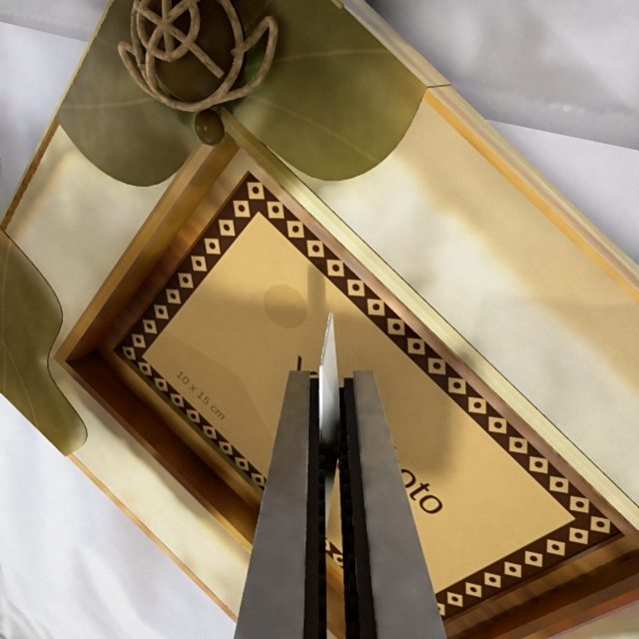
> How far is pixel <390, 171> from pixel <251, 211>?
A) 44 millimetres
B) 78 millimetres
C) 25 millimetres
A
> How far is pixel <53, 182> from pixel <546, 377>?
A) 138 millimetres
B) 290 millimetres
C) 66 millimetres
A
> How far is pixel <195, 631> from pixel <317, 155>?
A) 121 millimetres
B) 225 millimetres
B
